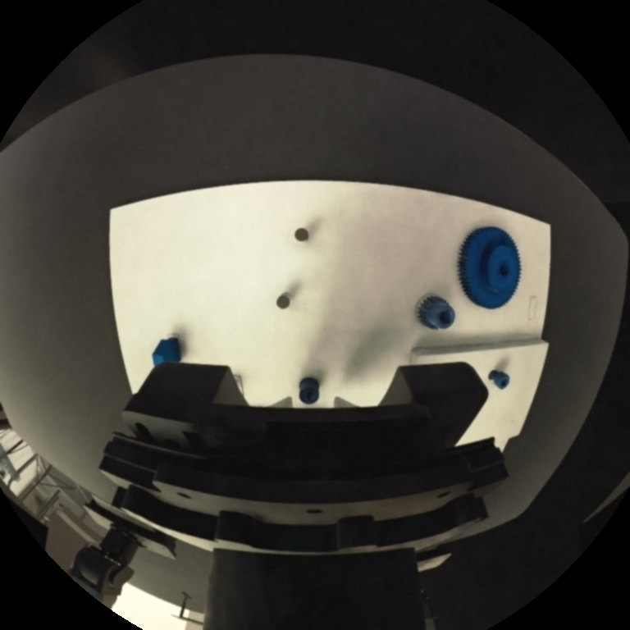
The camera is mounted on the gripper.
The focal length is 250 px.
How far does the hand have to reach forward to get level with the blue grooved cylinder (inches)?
0.2 in.
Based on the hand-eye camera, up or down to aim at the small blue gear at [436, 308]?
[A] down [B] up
[B] up
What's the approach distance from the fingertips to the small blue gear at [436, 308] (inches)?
0.7 in.
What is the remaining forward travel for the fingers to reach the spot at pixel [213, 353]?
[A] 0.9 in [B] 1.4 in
[A] 0.9 in
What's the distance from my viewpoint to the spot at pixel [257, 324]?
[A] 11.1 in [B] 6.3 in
[B] 6.3 in
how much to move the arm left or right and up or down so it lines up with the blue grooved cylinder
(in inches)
Left 0.2 in, then up 0.4 in.
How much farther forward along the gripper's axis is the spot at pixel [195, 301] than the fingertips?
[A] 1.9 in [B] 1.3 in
[B] 1.3 in
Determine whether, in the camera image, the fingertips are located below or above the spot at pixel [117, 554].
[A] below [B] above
[B] above
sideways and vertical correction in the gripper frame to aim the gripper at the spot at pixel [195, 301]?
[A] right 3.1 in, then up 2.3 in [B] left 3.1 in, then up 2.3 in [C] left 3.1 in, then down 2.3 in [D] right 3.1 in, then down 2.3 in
[B] left 3.1 in, then up 2.3 in
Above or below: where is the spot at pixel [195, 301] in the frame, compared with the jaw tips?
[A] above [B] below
[A] above
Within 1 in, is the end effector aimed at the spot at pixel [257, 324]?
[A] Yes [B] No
[B] No
